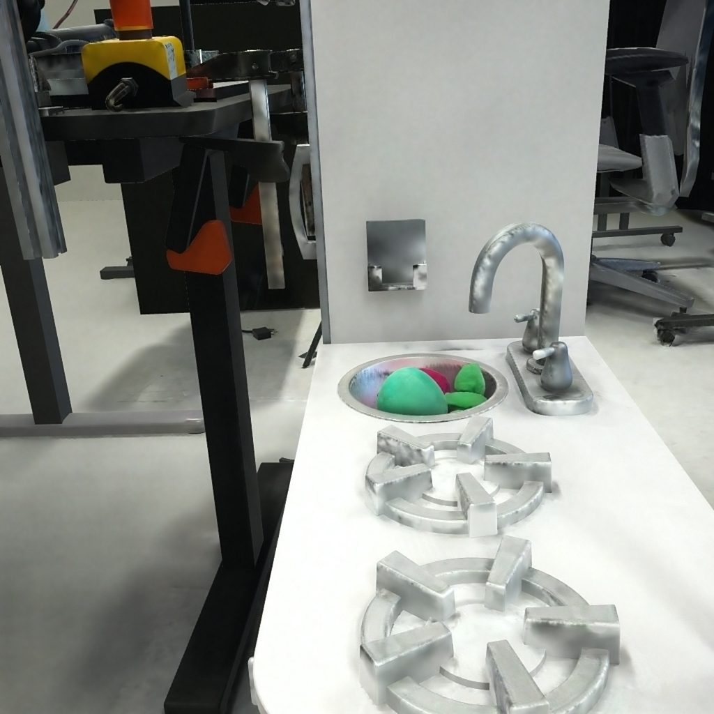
In this image, the depth of the toy tap knob at 558,378 is roughly 68.3 centimetres.
Seen from the camera, the surface at 335,289 lies at a depth of 84.9 centimetres.
The camera is separated from the surface at 270,345 by 216.4 centimetres.
